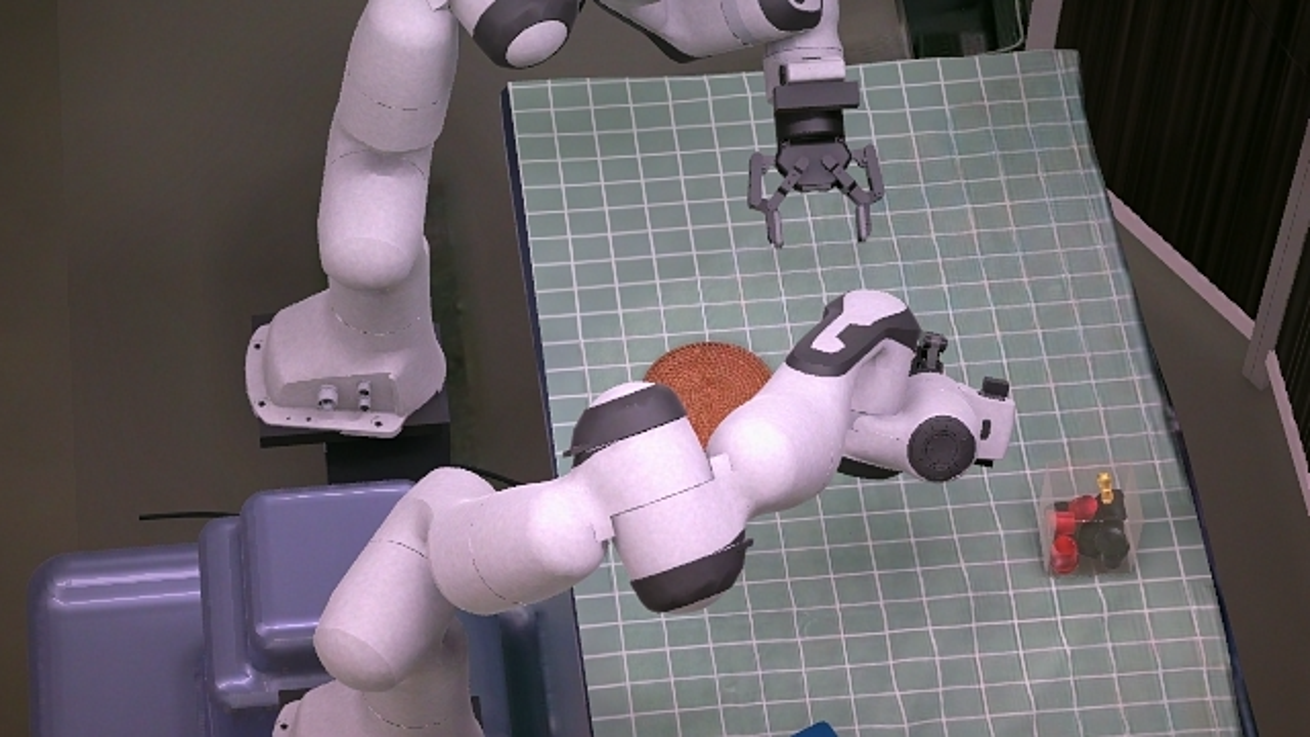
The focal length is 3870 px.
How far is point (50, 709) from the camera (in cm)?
452.1
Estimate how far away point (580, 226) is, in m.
4.513
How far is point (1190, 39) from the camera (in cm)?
506.6
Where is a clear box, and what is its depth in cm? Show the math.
Location: (1096, 529)
Endpoints: (1088, 458), (1093, 575)
Size in the image = √((1093 − 1088)² + (575 − 458)²) = 117 px
Actual size ≈ 13.2 cm
Distance from the camera = focal length × actual size / size in the image = 3870 × 13.2 / 117 = 436.6 cm
